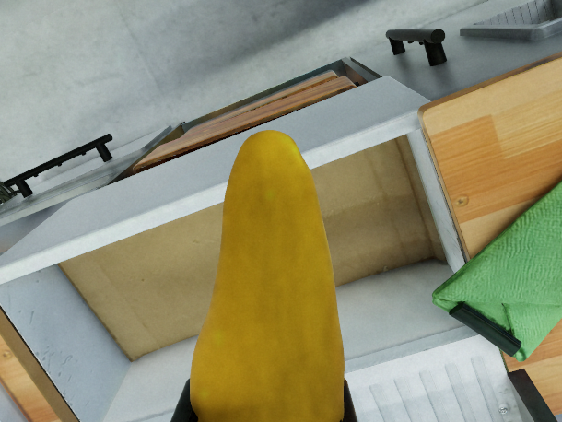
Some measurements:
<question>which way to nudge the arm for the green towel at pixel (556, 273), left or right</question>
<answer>right</answer>
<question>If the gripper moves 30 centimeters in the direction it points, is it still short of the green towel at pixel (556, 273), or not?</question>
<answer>no</answer>
